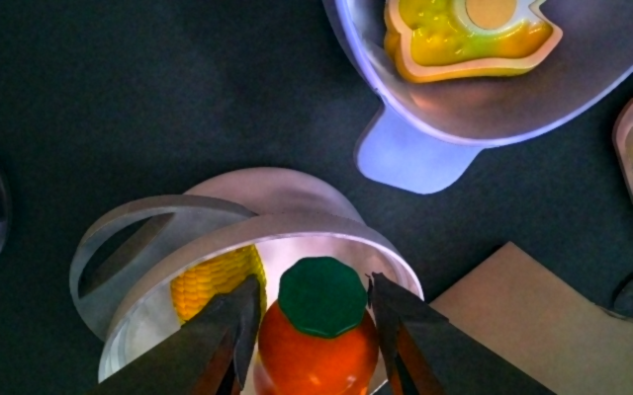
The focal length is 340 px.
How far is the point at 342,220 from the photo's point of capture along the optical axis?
0.358 feet

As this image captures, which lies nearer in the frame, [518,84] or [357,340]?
[357,340]

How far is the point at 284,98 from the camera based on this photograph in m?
0.14

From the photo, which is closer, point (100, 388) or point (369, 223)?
point (100, 388)

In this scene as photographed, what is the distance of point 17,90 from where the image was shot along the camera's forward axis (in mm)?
111

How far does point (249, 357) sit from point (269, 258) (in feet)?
0.25

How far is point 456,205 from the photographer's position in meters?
0.20

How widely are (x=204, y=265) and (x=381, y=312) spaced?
0.217ft

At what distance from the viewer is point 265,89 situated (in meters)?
0.13

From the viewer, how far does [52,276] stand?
0.482 feet

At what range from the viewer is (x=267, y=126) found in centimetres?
14.1

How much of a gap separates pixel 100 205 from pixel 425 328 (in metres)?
0.13

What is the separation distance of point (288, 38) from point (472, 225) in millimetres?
155

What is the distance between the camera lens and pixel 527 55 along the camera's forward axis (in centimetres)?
11.9

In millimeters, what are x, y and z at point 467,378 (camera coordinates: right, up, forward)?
(26, -32, 60)

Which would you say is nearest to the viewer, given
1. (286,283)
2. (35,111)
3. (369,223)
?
(286,283)

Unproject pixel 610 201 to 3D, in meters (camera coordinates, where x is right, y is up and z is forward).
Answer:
(0.206, -0.003, 0.240)
